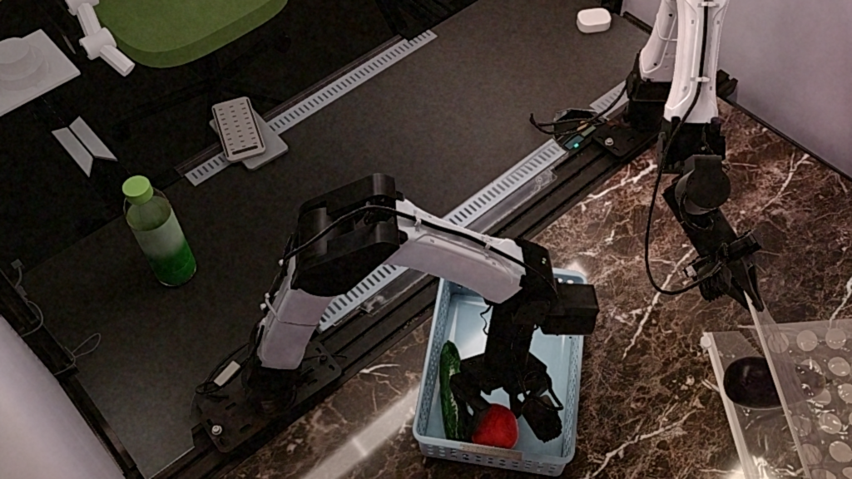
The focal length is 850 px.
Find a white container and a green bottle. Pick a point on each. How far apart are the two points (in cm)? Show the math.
White container: at (598, 17), depth ≈ 165.2 cm
Green bottle: at (158, 244), depth ≈ 124.6 cm
Difference across the image ≈ 85.2 cm
Depth difference = 165.2 − 124.6 = 40.6 cm
Total distance = √(difference across the image² + depth difference²) = √(85.2² + 40.6²) = 94.4 cm
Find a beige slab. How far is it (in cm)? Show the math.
Pixel: (247, 138)
Opposite edges: (219, 135), (257, 124)
Size in the image = √((257 − 219)² + (135 − 124)²) = 40 px
True size ≈ 7.0 cm
Distance = focal length × true size ÷ size in the image = 850 × 7.0 ÷ 40 = 148.8 cm
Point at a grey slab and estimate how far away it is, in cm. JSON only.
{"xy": [275, 144], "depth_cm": 149.8}
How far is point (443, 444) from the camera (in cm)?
108.9
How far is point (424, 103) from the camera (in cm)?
156.0
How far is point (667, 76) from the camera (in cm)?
134.2
